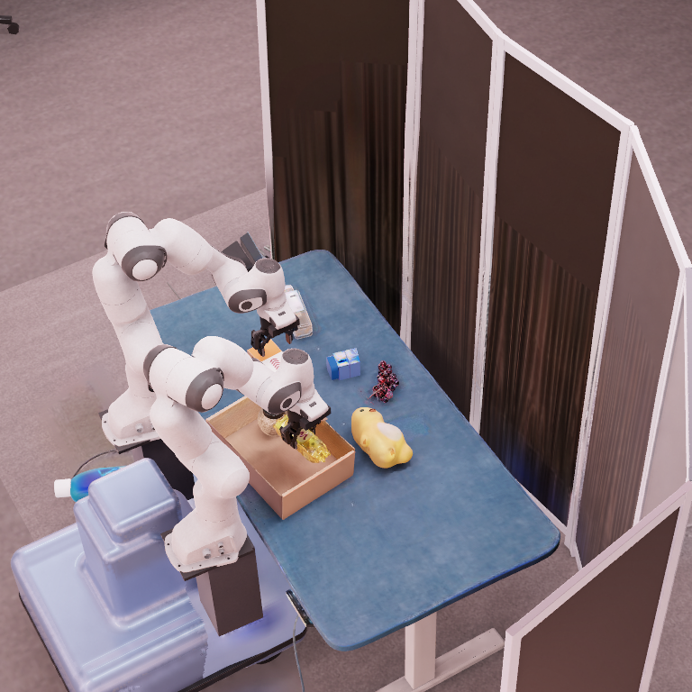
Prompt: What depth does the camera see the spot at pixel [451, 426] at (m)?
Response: 4.18

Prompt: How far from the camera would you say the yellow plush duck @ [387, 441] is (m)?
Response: 4.02

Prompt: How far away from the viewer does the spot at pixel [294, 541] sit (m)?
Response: 3.91

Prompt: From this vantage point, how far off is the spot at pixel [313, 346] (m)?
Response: 4.43

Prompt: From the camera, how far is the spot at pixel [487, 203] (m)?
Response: 4.22

